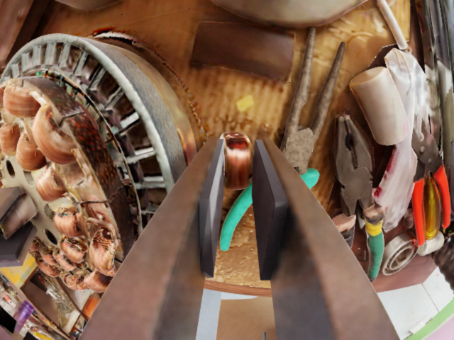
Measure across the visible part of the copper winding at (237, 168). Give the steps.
Physical size ≈ 2.8 cm
Opposite edges: (235, 131), (239, 189)
Apparent size = sqrt((239 - 235)^2 + (189 - 131)^2) = 58 px
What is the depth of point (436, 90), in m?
0.081
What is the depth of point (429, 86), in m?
0.086
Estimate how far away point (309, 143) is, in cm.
11.1
